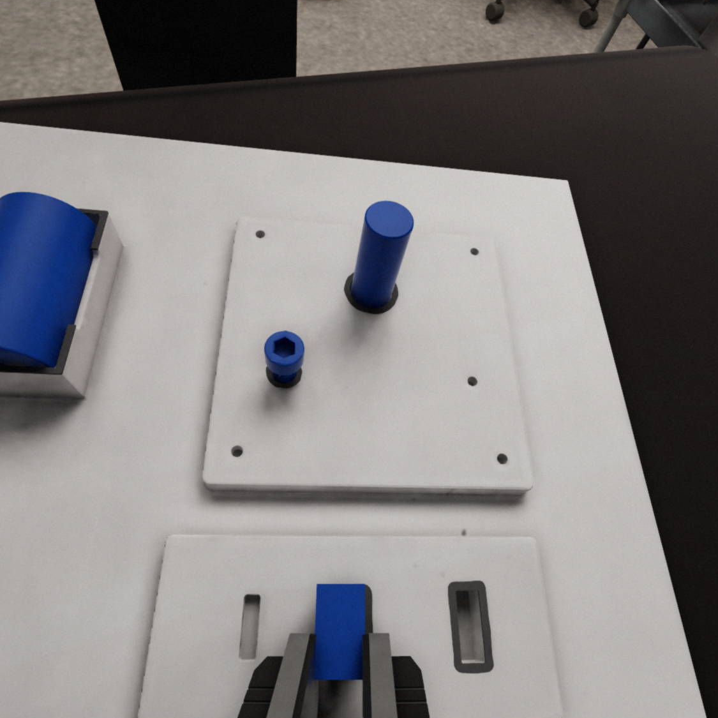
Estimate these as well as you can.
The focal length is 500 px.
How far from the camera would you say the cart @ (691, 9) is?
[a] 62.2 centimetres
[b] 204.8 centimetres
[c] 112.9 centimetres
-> c
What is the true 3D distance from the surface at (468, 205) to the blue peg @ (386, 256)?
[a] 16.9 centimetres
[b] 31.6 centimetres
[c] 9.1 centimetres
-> c
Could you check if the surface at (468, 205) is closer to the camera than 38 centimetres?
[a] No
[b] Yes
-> b
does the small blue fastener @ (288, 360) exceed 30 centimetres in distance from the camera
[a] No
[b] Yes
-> a
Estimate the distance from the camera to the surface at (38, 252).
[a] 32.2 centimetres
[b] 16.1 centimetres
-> b
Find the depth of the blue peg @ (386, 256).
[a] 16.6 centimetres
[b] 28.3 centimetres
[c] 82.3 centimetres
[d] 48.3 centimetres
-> a
